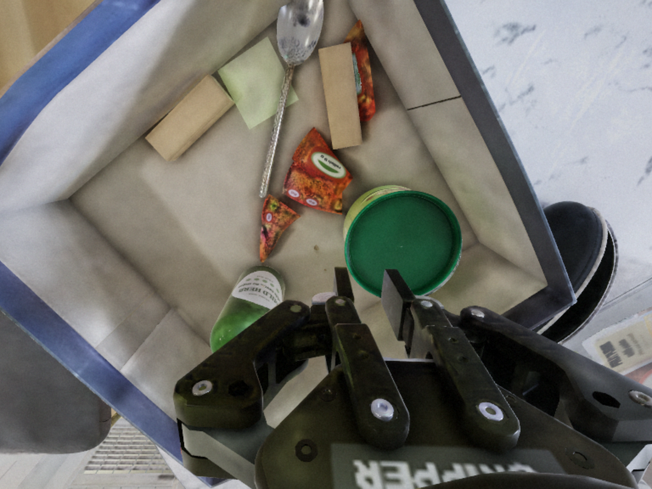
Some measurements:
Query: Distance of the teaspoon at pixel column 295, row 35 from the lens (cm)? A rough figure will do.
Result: The camera is 24 cm from the teaspoon at pixel column 295, row 35.
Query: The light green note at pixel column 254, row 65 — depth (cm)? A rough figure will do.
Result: 25 cm.
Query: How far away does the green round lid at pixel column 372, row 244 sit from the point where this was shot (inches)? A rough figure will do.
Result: 9 in from the camera.
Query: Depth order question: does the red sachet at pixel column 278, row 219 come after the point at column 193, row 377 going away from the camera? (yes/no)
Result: Yes.
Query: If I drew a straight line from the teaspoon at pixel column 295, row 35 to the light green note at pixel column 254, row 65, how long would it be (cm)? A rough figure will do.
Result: My estimate is 4 cm.
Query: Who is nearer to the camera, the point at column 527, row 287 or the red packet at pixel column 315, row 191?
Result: The point at column 527, row 287 is nearer.
